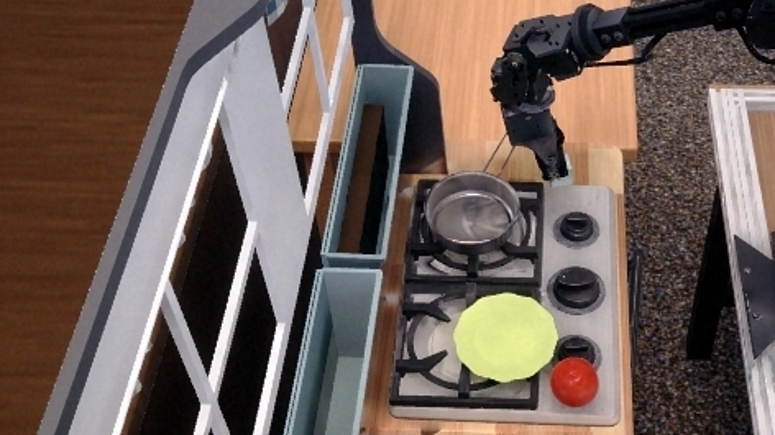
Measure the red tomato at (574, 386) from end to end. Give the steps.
Physical span ~ 4.4 cm
Edges: (574, 358), (574, 407)
Span in the image = 407 - 358 = 49 px
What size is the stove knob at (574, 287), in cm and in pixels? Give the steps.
Physical span ~ 4.7 cm
Edges: (553, 287), (600, 287)
Span in the image = 600 - 553 = 47 px
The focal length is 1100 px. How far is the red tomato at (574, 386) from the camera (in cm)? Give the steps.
Depth = focal length * physical span / span in the image = 1100 * 4.4 / 49 = 98.8 cm
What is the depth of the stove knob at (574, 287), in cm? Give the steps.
Depth = focal length * physical span / span in the image = 1100 * 4.7 / 47 = 110.0 cm
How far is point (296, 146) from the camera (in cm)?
131.5
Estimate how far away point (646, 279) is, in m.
1.80
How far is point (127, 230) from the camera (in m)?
0.50
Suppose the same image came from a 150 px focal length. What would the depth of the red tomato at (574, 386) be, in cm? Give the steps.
Depth = focal length * physical span / span in the image = 150 * 4.4 / 49 = 13.5 cm
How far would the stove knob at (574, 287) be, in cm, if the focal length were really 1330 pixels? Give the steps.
Depth = focal length * physical span / span in the image = 1330 * 4.7 / 47 = 133.0 cm
